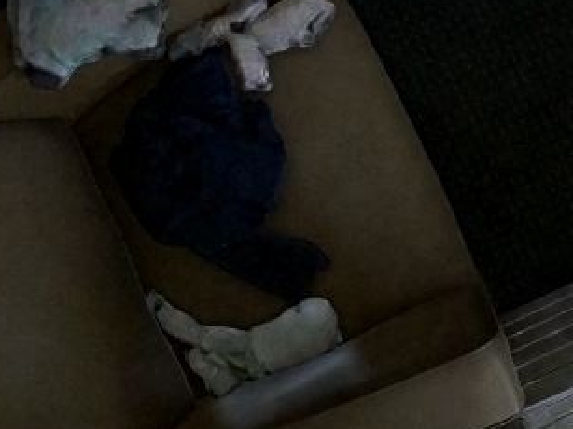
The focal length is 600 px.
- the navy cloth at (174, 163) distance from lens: 86.8 cm.
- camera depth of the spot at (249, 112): 87.1 cm.
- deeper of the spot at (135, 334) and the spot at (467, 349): The spot at (135, 334).
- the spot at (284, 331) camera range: 91.3 cm.
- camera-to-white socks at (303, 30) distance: 85.6 cm.
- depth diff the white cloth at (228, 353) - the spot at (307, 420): 24.5 cm.
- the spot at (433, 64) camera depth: 126.9 cm.
